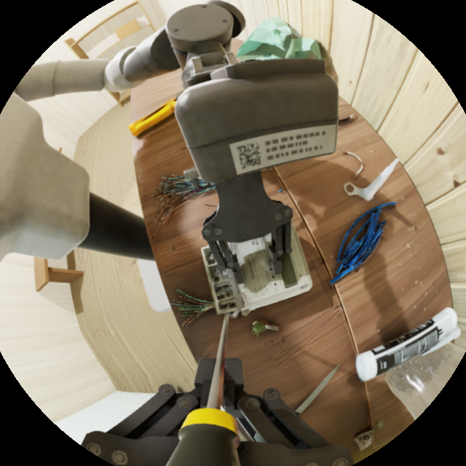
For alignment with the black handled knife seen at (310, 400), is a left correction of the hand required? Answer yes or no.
No

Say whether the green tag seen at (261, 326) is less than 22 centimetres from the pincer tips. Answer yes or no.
Yes

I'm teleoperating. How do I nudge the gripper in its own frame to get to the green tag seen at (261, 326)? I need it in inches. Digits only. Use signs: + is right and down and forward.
2, 3, 5

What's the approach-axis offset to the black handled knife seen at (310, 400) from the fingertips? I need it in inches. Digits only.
3

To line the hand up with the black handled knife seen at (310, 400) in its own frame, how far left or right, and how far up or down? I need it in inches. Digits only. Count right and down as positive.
6, 9

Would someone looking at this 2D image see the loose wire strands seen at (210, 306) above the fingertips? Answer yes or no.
Yes

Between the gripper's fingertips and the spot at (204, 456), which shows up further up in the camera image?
The gripper's fingertips

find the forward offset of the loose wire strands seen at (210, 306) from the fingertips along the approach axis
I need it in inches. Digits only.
6

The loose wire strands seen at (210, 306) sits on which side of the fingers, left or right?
left

